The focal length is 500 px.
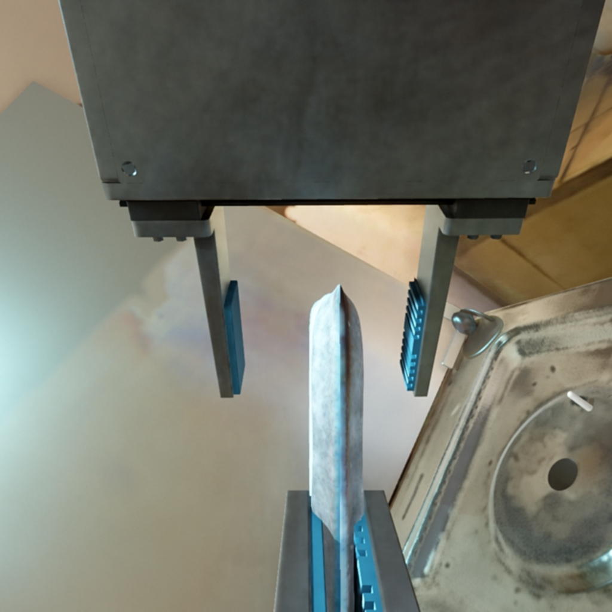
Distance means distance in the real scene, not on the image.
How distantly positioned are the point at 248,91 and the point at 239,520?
35.8cm

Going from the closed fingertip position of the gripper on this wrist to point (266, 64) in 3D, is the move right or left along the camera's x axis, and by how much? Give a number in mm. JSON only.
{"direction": "left", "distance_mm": 19}

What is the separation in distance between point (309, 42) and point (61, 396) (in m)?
0.39

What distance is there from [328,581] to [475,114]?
13.1 centimetres

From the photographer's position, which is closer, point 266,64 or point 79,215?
point 266,64

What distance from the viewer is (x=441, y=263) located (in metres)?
0.18

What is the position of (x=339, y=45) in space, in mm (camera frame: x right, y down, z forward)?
(9, -71, 135)

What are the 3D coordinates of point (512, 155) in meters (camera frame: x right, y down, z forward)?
(0.063, -0.046, 0.151)

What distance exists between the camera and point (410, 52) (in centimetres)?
13.6

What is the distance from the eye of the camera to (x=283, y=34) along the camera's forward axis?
0.13 meters

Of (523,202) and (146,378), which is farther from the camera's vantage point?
(146,378)

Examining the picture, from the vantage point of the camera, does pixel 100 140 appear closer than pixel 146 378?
Yes

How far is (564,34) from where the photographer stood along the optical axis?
134 millimetres

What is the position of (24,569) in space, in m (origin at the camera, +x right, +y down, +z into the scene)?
(-0.217, 0.203, 0.381)

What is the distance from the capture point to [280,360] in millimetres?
454

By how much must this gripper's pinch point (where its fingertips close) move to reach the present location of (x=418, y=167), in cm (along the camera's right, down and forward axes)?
(2.7, -10.2, 2.2)

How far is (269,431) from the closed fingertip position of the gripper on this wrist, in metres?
0.31

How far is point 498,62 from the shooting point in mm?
137

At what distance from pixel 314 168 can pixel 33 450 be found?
37.8 centimetres

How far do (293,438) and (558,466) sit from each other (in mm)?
209

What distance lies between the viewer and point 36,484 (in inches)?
15.77

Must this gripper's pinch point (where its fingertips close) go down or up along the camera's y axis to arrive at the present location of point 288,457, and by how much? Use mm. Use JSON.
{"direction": "down", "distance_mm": 72}

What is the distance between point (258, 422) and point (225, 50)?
0.34 m

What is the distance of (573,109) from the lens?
14.4cm

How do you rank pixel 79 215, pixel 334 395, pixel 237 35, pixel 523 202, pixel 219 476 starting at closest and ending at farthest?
pixel 334 395 → pixel 237 35 → pixel 523 202 → pixel 219 476 → pixel 79 215

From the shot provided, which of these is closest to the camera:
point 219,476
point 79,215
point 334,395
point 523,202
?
point 334,395

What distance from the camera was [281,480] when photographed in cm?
42.0
